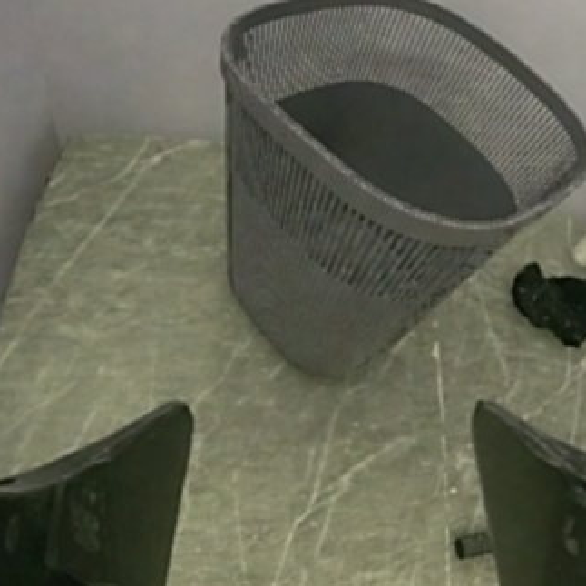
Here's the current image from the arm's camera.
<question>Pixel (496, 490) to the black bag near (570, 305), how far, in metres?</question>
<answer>0.596m</answer>
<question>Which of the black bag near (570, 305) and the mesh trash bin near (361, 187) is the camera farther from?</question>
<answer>the black bag</answer>
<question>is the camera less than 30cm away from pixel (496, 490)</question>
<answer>yes</answer>
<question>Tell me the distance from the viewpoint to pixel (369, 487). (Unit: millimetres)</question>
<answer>472mm</answer>
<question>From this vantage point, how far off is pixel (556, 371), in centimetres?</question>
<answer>58.4cm</answer>
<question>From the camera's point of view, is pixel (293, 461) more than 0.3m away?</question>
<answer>yes</answer>
